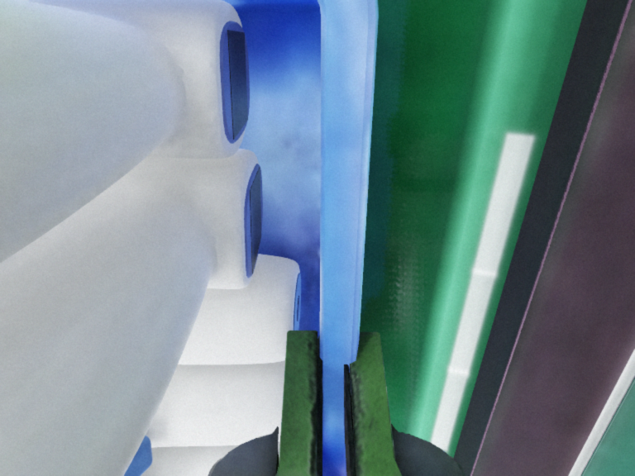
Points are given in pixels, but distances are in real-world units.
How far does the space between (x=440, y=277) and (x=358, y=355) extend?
104mm

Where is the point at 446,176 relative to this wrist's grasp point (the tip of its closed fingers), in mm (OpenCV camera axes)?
(44, -55, 59)

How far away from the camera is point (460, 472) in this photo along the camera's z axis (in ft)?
0.274

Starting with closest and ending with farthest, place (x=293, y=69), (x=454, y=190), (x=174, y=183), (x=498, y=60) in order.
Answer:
(x=174, y=183) < (x=293, y=69) < (x=498, y=60) < (x=454, y=190)

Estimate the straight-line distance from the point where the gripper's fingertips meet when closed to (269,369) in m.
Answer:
0.041

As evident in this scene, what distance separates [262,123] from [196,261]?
0.222 feet

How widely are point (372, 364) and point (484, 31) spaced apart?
0.111m

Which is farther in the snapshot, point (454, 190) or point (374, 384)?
point (454, 190)

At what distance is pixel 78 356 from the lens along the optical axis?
0.049m

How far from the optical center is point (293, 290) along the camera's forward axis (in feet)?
0.441

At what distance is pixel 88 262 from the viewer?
6.4 centimetres

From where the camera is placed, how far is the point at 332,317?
0.097 metres

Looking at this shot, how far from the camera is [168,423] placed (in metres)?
0.143

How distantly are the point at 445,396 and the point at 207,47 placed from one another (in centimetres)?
20.5

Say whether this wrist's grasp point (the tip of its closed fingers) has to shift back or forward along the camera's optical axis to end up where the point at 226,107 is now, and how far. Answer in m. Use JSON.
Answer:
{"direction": "back", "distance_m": 0.027}

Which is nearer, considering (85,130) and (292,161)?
(85,130)

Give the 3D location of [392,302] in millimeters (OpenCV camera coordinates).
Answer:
(33, 28, 210)

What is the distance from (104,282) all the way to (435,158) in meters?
0.136

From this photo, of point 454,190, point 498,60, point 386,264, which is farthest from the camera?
point 386,264

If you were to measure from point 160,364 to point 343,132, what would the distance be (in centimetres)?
4.4

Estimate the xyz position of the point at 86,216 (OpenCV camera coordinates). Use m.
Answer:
(-0.039, -0.004, 0.080)

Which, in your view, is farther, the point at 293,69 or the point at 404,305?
the point at 404,305

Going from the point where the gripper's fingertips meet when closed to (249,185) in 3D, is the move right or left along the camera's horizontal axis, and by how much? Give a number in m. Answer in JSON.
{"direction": "left", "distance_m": 0.019}

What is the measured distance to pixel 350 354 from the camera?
101mm

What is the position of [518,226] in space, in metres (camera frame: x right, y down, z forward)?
(0.076, -0.005, 0.180)

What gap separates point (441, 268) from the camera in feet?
0.644

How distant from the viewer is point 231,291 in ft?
0.425
